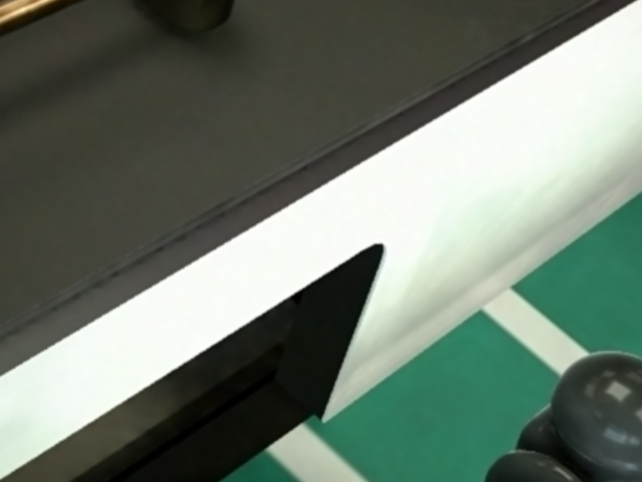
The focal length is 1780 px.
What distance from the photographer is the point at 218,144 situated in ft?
1.230

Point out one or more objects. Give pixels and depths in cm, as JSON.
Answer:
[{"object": "foosball rod", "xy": [619, 432], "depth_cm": 35.6}]

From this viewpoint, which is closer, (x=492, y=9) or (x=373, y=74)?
(x=373, y=74)

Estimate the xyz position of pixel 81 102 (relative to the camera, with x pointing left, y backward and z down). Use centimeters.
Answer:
(5.0, -37.4, -2.9)

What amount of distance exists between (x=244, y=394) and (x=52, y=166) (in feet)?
1.102

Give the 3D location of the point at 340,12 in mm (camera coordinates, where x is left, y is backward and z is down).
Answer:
(-4, -415, -53)

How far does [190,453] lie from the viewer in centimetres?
46.0

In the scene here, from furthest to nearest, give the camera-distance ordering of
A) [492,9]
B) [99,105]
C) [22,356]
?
[492,9], [99,105], [22,356]

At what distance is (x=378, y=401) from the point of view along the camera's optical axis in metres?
0.486

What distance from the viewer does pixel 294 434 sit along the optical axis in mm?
472

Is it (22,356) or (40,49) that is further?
(40,49)

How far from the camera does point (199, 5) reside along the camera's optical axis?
38.8 cm

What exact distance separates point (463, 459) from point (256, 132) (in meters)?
0.138

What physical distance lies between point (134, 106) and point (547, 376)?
179mm

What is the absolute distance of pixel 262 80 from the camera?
392 millimetres

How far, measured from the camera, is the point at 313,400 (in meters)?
0.475

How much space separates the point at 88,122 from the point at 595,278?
0.217 metres

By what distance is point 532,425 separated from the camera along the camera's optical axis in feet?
1.232
